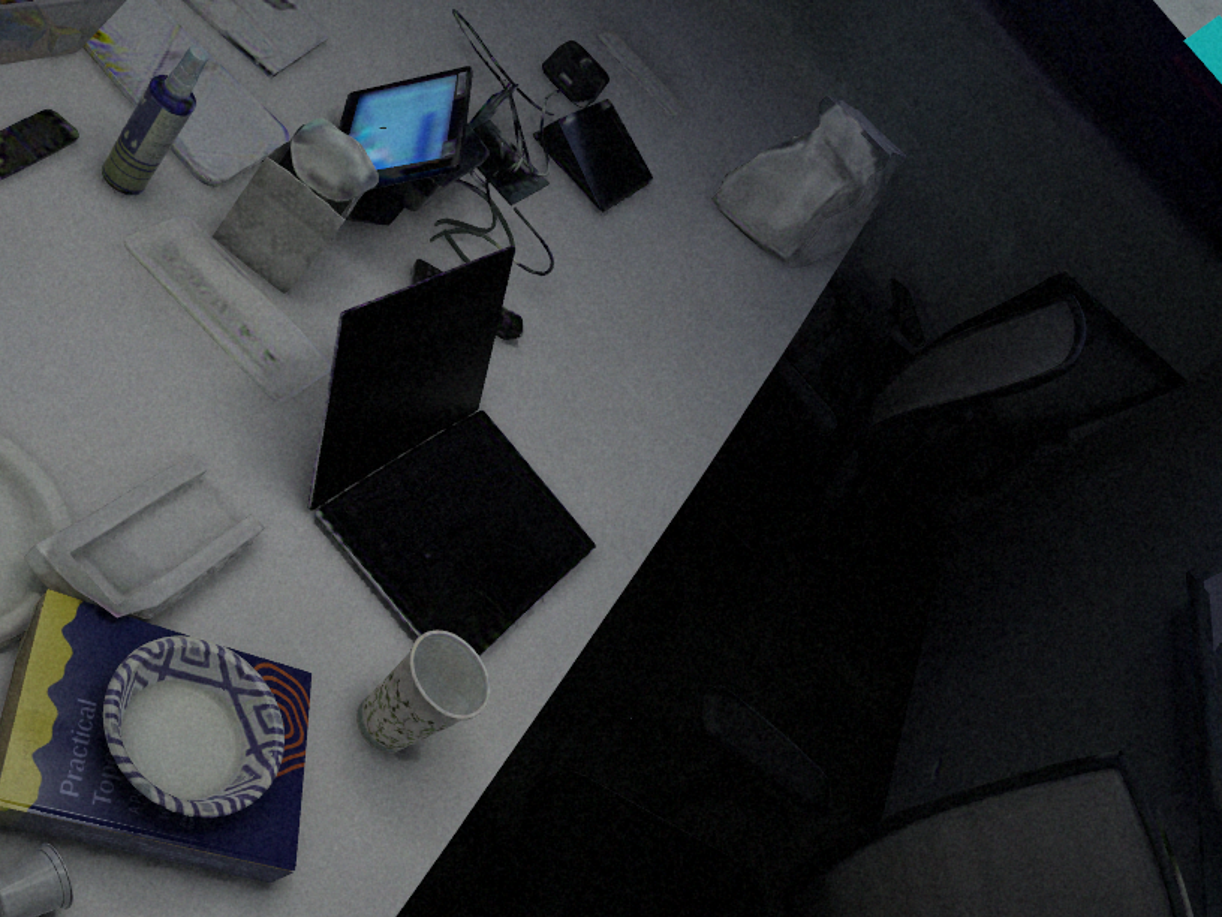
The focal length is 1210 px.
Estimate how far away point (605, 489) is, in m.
1.64
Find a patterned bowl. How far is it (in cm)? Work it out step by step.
Pixel: (160, 730)
Edges: (125, 659), (261, 795)
Size in the image = √((261 - 125)² + (795 - 659)²) = 192 px
Physical size ≈ 15.1 cm
Depth = focal length × physical size / size in the image = 1210 × 15.1 / 192 = 95.2 cm
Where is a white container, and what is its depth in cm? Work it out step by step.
Pixel: (104, 547)
Edges: (117, 497), (177, 600)
Size in the image = √((177 - 117)² + (600 - 497)²) = 119 px
Physical size ≈ 10.5 cm
Depth = focal length × physical size / size in the image = 1210 × 10.5 / 119 = 106.8 cm
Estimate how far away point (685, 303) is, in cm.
211.7
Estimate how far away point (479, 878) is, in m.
2.08
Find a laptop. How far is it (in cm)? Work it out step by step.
Pixel: (493, 531)
Edges: (388, 293), (485, 651)
Size in the image = √((485 - 388)² + (651 - 293)²) = 371 px
Physical size ≈ 39.5 cm
Depth = focal length × physical size / size in the image = 1210 × 39.5 / 371 = 128.8 cm
